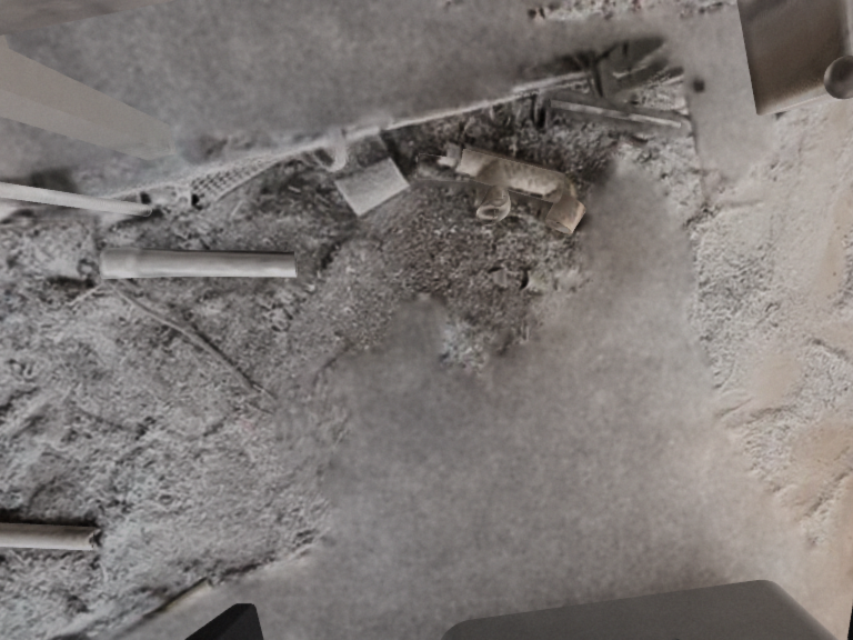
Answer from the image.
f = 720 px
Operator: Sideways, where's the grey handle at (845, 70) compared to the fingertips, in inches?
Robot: right by 6.5 in
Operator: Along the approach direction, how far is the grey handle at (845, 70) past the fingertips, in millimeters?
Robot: 328 mm
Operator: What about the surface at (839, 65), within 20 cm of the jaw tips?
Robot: no
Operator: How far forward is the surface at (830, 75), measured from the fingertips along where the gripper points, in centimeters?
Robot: 33.3 cm
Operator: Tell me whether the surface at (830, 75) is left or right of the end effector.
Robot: right
